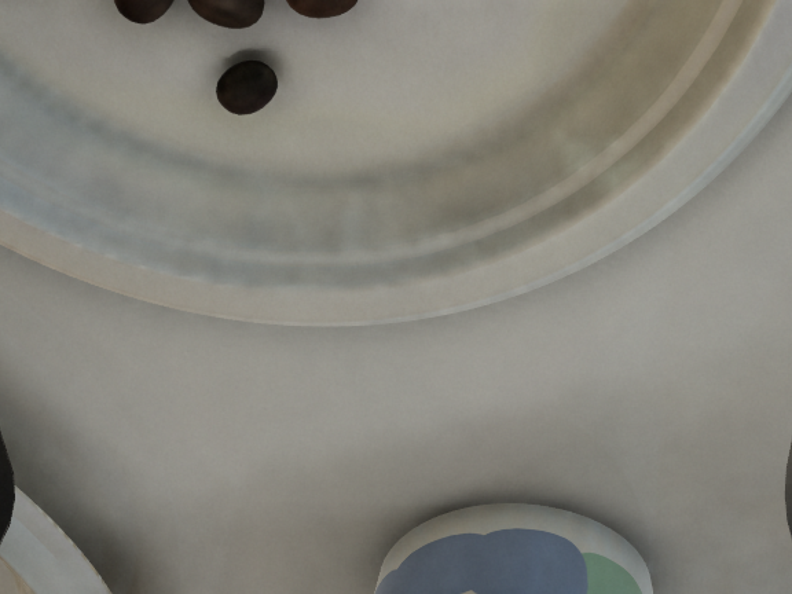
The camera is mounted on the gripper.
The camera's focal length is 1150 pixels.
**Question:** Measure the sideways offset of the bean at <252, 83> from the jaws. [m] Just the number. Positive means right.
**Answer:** -0.027

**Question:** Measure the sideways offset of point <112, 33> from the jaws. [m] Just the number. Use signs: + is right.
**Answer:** -0.047

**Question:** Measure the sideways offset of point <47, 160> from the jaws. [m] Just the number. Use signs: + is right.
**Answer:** -0.059

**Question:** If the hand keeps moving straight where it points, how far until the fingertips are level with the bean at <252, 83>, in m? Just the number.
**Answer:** 0.076

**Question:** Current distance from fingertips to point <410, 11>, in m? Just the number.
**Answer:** 0.079

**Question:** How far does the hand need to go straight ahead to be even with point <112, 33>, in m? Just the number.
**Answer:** 0.082

